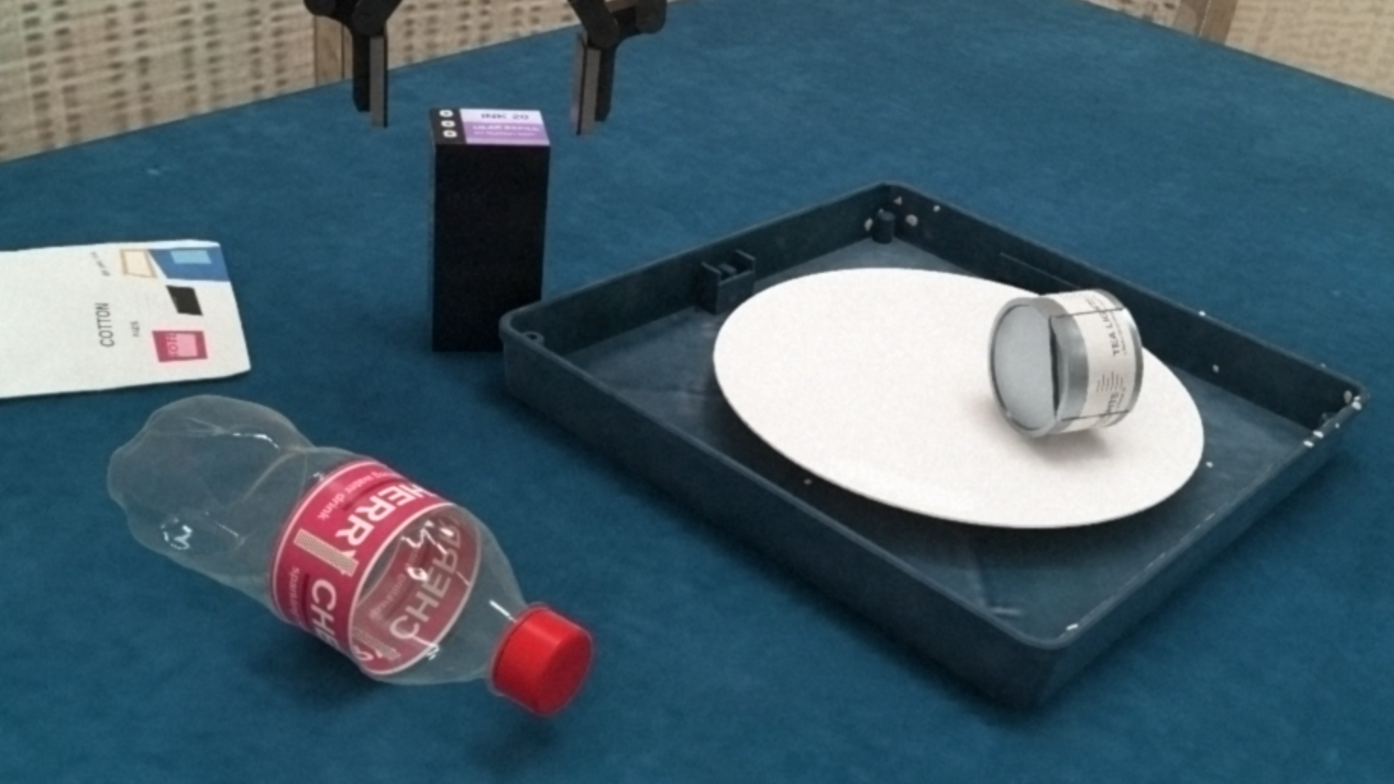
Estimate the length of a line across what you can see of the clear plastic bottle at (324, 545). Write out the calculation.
Real size: about 5.9 cm
Opposite edges: (283, 620), (373, 459)
Apparent size = sqrt((373 - 283)^2 + (620 - 459)^2) = 184 px
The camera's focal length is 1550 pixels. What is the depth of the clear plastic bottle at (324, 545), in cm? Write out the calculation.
Depth = focal length * real size / apparent size = 1550 * 5.9 / 184 = 49.7 cm
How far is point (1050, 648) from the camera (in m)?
0.502
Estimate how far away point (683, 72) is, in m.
1.022
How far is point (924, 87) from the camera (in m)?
1.046
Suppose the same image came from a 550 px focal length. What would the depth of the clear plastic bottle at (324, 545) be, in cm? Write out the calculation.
Depth = focal length * real size / apparent size = 550 * 5.9 / 184 = 17.6 cm
